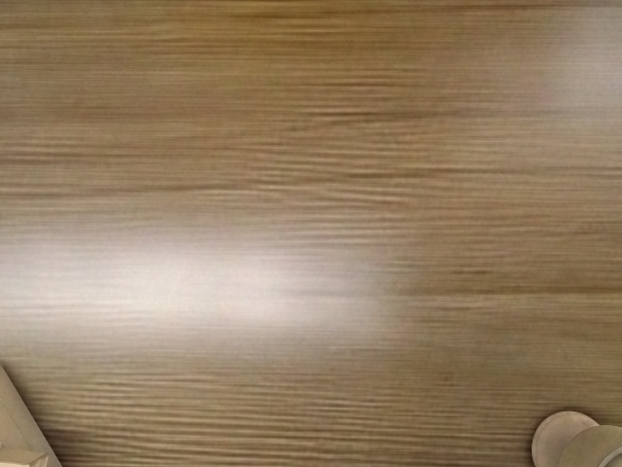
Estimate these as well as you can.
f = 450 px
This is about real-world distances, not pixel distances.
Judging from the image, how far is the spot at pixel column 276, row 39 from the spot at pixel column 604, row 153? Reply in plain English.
I'd say 203 mm.

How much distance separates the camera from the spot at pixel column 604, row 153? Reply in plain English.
Its depth is about 261 mm.

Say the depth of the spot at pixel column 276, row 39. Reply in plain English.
It's 272 mm away.

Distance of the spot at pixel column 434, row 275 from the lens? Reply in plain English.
Approximately 254 mm.

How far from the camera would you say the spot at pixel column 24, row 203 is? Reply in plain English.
Depth: 263 mm.

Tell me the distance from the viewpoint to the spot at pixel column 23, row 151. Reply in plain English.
Depth: 267 mm.

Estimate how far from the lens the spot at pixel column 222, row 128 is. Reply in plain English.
The spot at pixel column 222, row 128 sits about 266 mm away.

